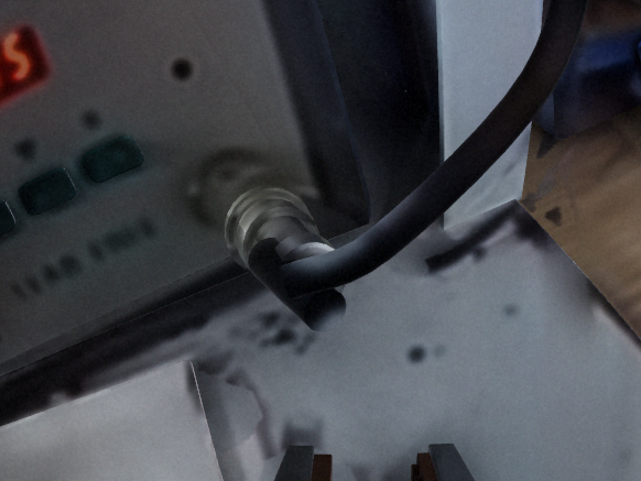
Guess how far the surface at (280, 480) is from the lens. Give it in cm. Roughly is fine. 8 cm
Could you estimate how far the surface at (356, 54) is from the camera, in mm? 206 mm
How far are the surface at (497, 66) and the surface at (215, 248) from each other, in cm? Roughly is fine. 7 cm
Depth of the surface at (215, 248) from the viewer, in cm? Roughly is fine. 12 cm
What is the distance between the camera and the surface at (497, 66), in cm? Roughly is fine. 11 cm
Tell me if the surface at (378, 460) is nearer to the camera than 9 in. Yes
